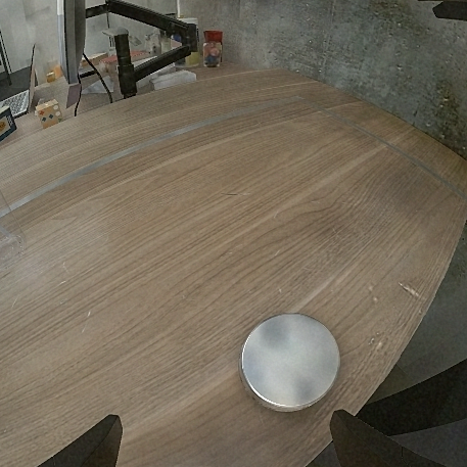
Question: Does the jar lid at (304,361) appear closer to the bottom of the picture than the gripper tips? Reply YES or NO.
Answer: NO

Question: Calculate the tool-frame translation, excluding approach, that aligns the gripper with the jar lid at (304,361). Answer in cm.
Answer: right: 6.6 centimetres, down: 3.7 centimetres

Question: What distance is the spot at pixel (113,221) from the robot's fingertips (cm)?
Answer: 27.9 centimetres

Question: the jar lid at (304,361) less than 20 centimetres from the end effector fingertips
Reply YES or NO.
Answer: YES

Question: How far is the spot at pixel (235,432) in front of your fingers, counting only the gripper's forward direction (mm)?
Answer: 71 millimetres

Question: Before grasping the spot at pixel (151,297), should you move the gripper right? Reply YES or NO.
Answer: NO

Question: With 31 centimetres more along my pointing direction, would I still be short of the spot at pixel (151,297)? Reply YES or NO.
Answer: NO

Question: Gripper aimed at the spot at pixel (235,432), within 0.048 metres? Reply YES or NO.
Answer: NO

